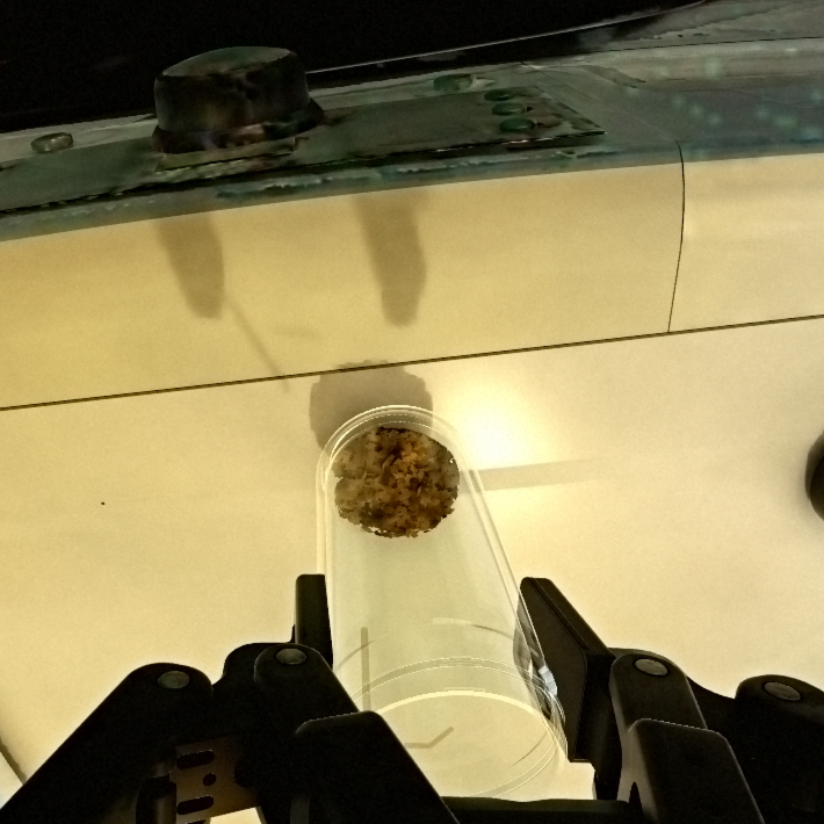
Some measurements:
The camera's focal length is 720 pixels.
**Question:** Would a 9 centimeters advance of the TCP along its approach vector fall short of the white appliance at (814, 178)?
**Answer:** No

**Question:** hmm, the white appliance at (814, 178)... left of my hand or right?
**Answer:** right

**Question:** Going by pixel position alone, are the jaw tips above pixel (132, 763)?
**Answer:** Yes

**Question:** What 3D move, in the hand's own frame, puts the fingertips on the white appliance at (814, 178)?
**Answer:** Right: 10.7 centimeters / up: 10.0 centimeters / forward: 4.2 centimeters

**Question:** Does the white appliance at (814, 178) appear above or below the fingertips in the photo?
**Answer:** Above

